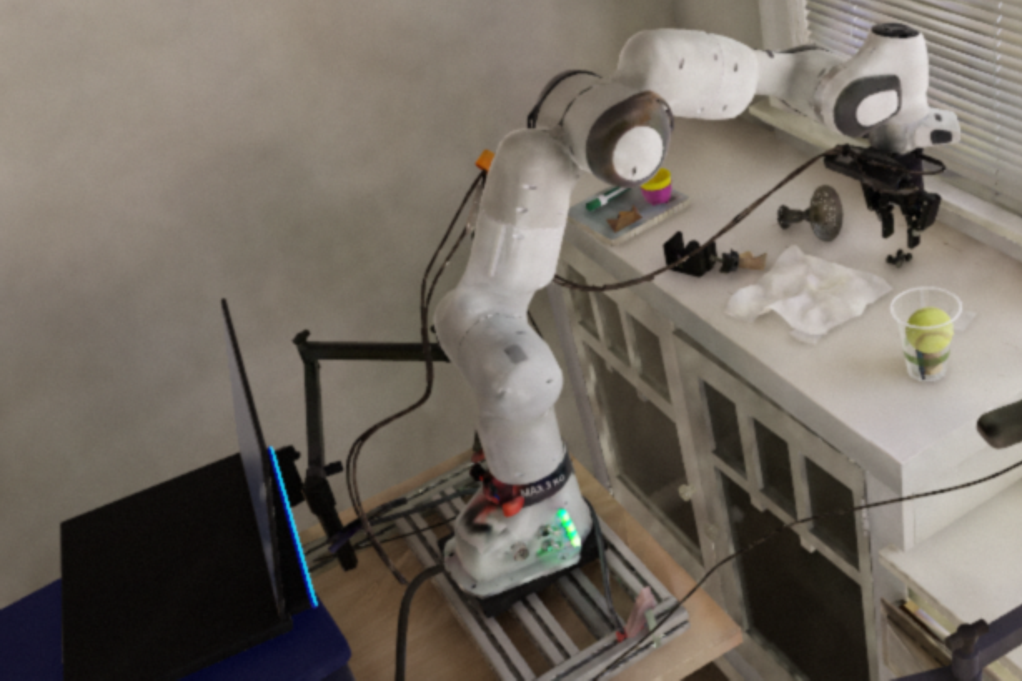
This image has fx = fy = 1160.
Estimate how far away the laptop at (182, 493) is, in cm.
155.0
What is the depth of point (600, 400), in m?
2.562
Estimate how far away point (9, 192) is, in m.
1.870
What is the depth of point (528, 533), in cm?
163.3
